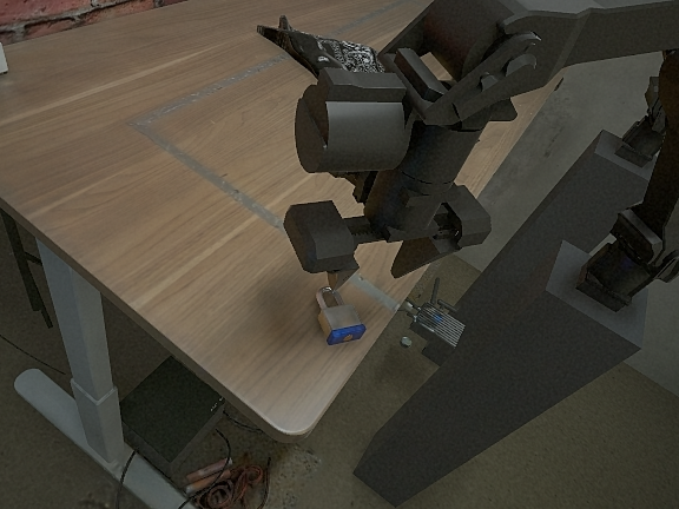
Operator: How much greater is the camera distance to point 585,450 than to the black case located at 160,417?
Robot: 47.8cm
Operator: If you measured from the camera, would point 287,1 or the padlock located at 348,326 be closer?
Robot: the padlock located at 348,326
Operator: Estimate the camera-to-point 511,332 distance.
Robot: 76.1cm
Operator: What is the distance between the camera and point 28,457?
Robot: 106.7cm
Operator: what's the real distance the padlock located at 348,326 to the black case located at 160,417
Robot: 82.1cm
